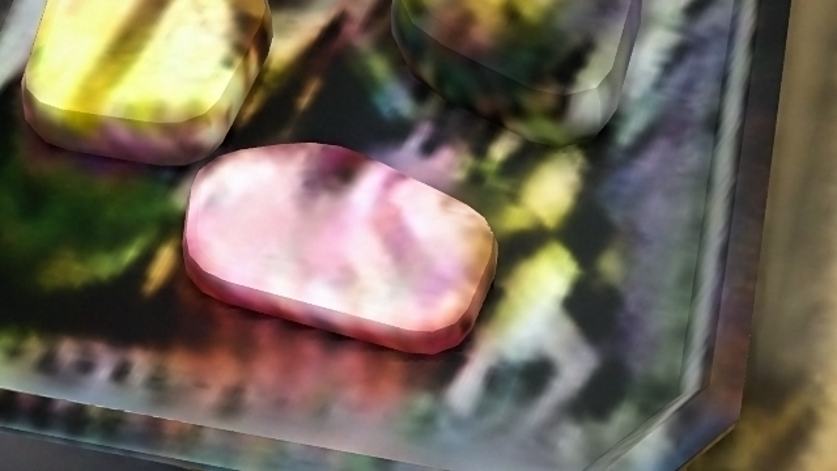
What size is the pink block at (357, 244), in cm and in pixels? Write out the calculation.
Actual size ≈ 10.8 cm
Opposite edges: (187, 198), (491, 281)
Apparent size = √((491 - 187)² + (281 - 198)²) = 315 px
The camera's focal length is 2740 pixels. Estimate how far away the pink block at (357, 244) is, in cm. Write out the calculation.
Depth = focal length · actual size / apparent size = 2740 · 10.8 / 315 = 93.9 cm
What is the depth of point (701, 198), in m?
0.936
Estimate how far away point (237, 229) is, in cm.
90.8
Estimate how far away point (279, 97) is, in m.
0.974
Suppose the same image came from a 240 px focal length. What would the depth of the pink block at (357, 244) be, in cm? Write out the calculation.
Depth = focal length · actual size / apparent size = 240 · 10.8 / 315 = 8.2 cm
